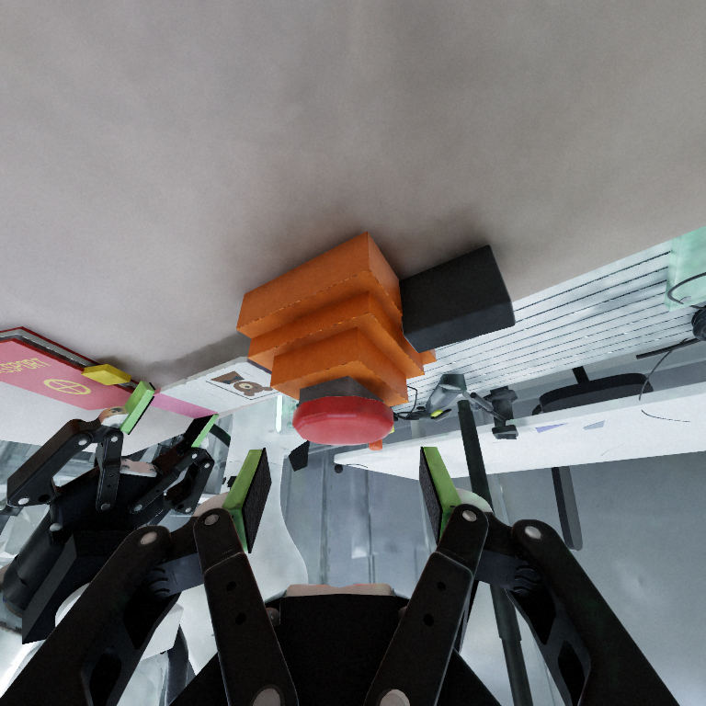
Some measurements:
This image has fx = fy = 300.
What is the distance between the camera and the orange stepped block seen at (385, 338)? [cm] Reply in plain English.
Measured from the camera, the orange stepped block seen at (385, 338) is 16.2 cm away.
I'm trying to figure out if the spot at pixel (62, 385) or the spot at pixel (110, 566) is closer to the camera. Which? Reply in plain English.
The spot at pixel (62, 385) and the spot at pixel (110, 566) differ in depth, and the closer of them is the spot at pixel (110, 566).
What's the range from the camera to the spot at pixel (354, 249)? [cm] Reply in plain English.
The spot at pixel (354, 249) is at a depth of 15.0 cm.
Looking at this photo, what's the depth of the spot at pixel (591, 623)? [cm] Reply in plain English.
The distance from the camera to the spot at pixel (591, 623) is 7.2 cm.
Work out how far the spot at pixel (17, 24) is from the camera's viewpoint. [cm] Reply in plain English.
Along the camera's viewing axis, the spot at pixel (17, 24) is 8.9 cm out.
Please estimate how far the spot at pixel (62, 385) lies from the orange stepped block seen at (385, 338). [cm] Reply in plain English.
The real-world distance between the spot at pixel (62, 385) and the orange stepped block seen at (385, 338) is approximately 31.3 cm.
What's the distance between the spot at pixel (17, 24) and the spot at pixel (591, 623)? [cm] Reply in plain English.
Straight-line distance, the spot at pixel (17, 24) to the spot at pixel (591, 623): 23.1 cm.
